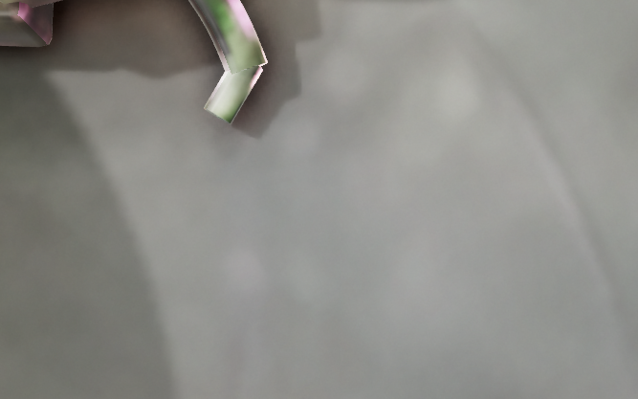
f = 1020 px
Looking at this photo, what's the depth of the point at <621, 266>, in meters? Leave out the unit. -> 0.126
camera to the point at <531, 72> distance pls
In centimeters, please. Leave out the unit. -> 13.2
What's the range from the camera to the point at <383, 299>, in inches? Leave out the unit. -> 5.0
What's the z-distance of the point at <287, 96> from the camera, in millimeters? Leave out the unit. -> 135
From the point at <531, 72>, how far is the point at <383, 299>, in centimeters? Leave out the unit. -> 3.5
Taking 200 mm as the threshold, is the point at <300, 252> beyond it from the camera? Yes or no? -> No.
